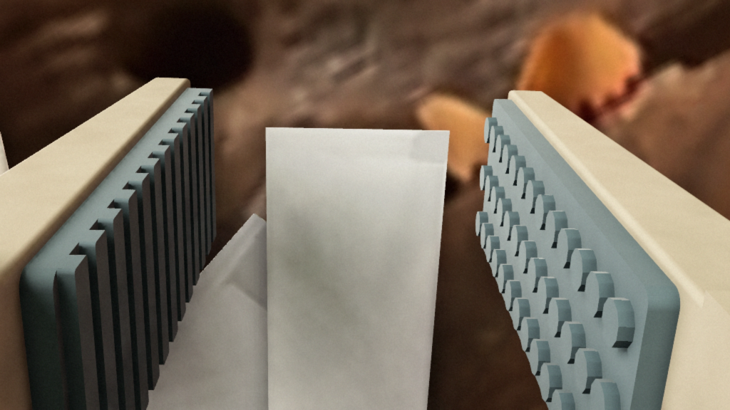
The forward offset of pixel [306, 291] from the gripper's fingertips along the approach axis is seven millimetres.
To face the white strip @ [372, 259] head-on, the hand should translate three millimetres right and fifteen millimetres down.
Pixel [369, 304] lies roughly twenty-four millimetres from the fingertips.
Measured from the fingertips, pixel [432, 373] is forty-three millimetres away.
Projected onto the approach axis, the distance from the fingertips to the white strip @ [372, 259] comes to seven millimetres.
